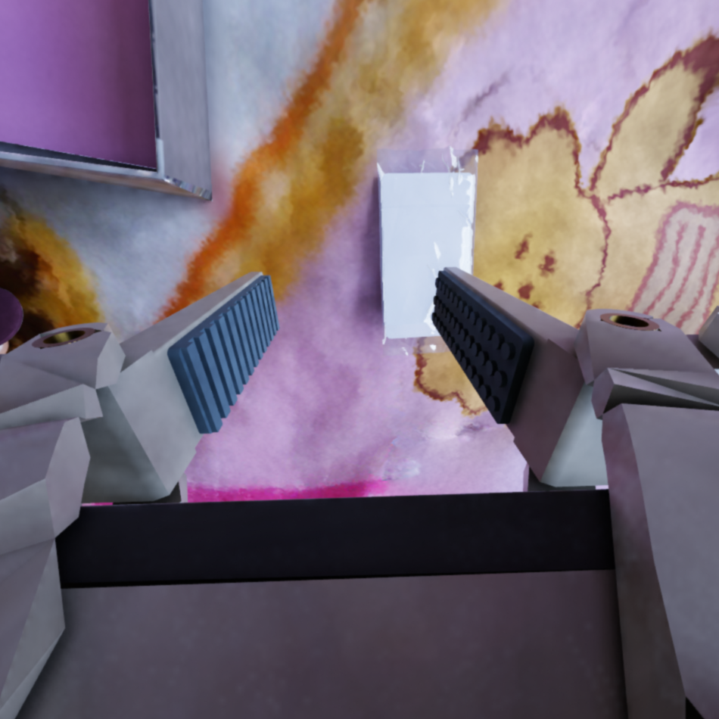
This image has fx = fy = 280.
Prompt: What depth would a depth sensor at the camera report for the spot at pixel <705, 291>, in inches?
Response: about 6 inches

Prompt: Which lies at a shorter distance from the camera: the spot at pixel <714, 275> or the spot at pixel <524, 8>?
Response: the spot at pixel <524, 8>

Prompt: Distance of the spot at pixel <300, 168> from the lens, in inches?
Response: about 5 inches

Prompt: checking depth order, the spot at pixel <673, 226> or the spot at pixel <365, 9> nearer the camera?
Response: the spot at pixel <365, 9>

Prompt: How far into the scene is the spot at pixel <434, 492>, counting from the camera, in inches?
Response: about 8 inches

